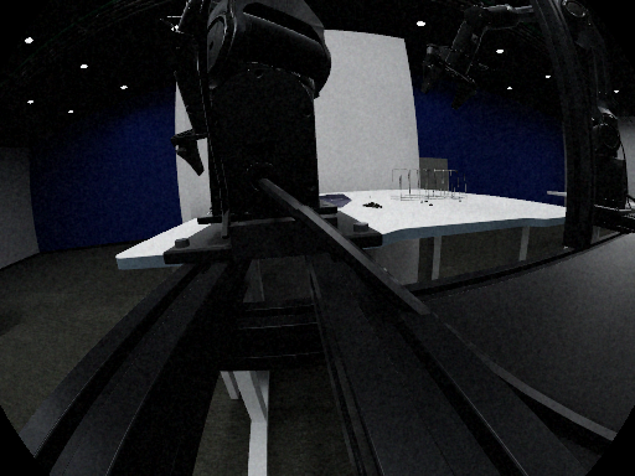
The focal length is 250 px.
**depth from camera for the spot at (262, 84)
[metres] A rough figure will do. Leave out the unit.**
0.11

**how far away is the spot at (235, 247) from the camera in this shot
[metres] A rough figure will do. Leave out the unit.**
0.12

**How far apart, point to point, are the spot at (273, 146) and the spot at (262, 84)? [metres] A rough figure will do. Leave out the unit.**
0.04

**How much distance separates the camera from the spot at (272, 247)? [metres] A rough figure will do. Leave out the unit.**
0.12

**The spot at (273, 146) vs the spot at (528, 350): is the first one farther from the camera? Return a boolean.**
true

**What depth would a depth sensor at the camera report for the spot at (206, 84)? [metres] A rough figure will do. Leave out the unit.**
0.09

